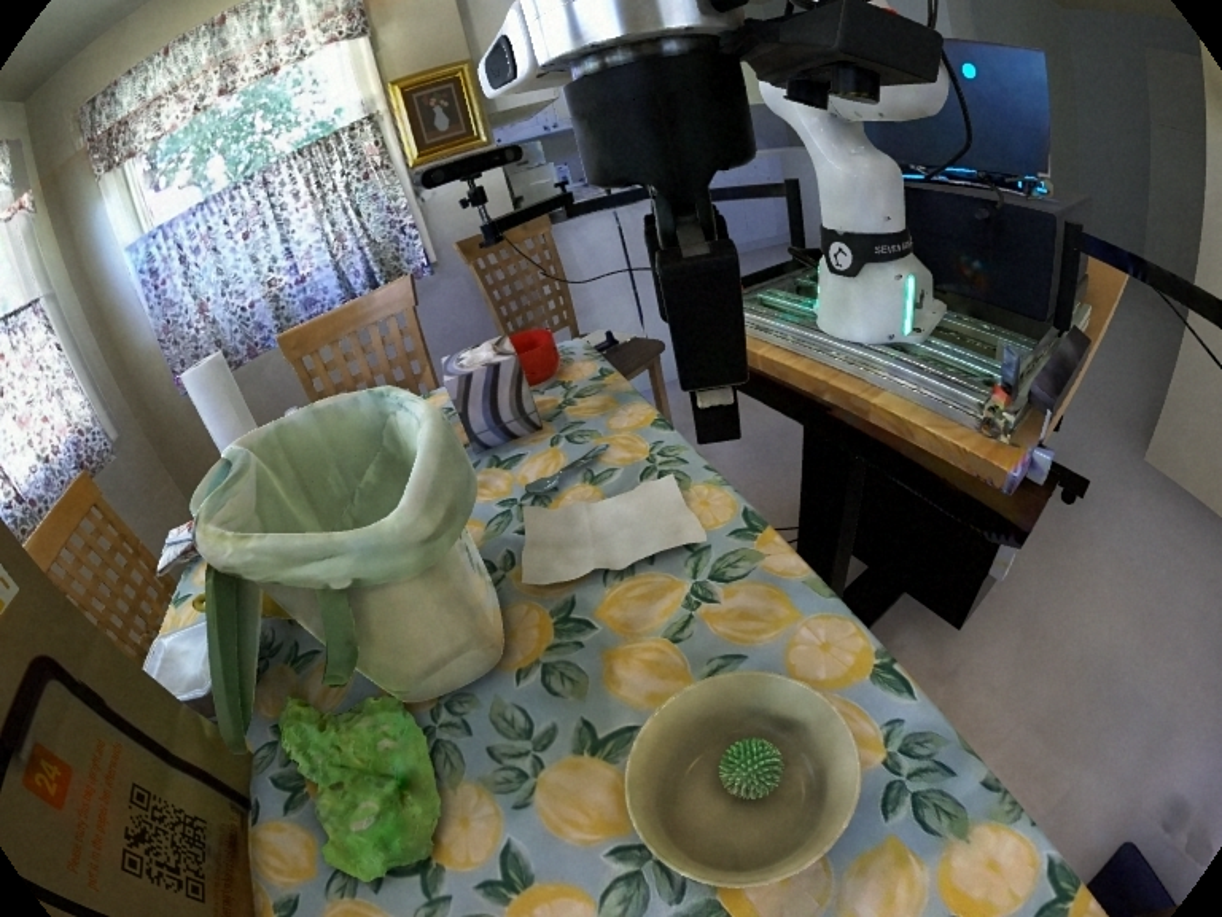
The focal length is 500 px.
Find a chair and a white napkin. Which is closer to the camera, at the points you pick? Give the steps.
Chair: pixel (350, 323), depth ~ 120.2 cm
White napkin: pixel (618, 519), depth ~ 54.9 cm
Compare the depths: 54.9 < 120.2
Answer: white napkin
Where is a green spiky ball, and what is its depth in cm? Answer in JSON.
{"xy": [742, 771], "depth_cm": 27.2}
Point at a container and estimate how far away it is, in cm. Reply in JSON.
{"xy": [419, 513], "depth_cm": 29.7}
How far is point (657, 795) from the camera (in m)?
0.288
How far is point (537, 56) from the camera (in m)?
0.150
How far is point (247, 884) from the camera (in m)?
0.237
